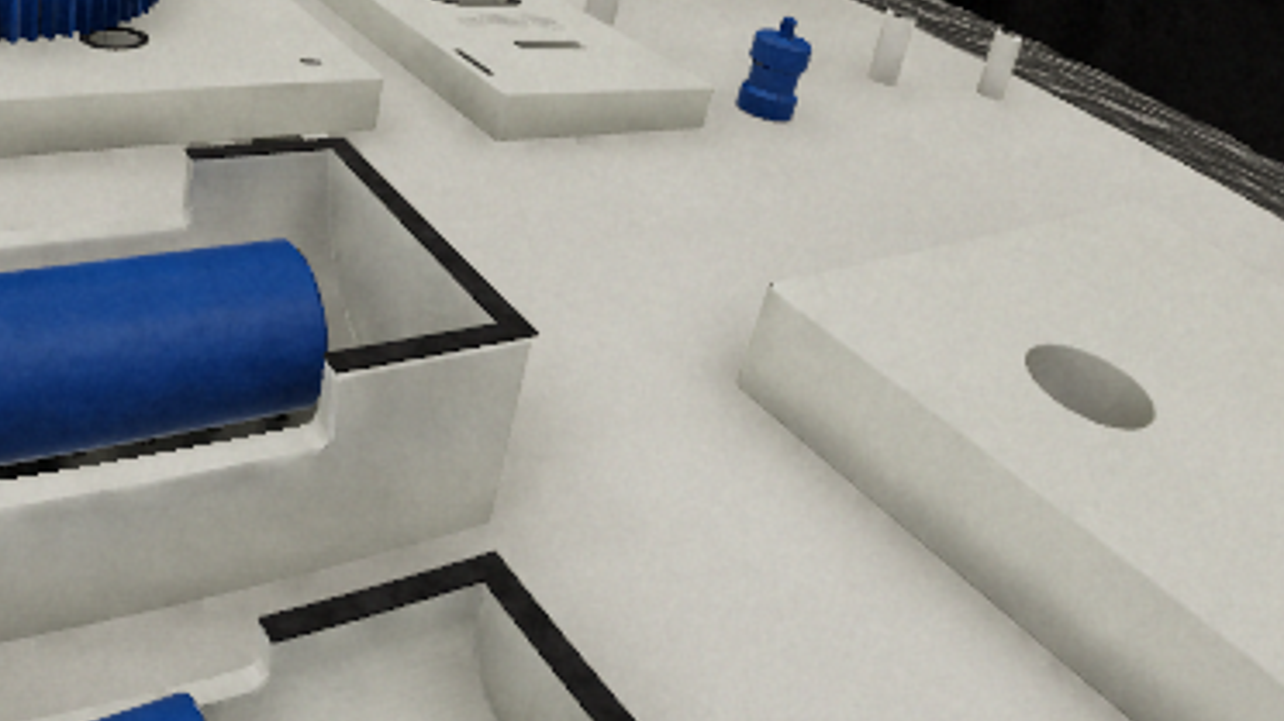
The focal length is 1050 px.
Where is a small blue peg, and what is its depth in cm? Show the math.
Location: (774, 77)
Endpoints: (762, 116), (790, 17)
Size in the image = sqrt((790 - 762)^2 + (116 - 17)^2) = 103 px
True size: about 2.1 cm
Distance from the camera = focal length * true size / size in the image = 1050 * 2.1 / 103 = 21.4 cm
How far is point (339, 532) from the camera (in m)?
0.08
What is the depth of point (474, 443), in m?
0.09
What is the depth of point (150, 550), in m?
0.07
